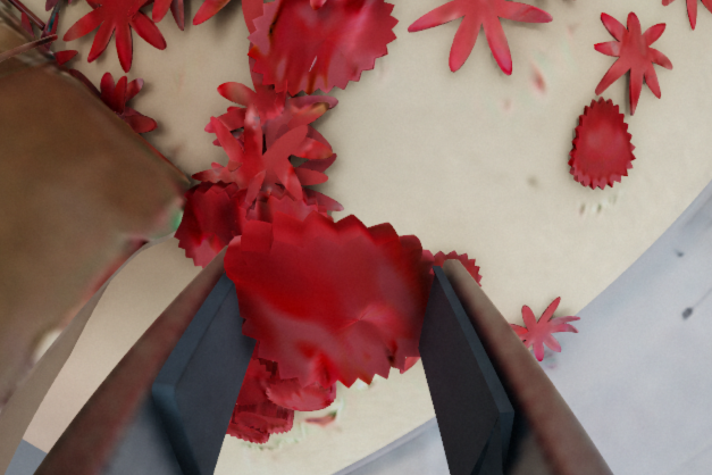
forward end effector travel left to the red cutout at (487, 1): 79 millimetres
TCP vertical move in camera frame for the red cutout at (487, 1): Up
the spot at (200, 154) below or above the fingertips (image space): Above
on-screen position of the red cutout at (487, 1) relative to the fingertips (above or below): Above
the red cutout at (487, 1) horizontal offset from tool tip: Right 58 millimetres
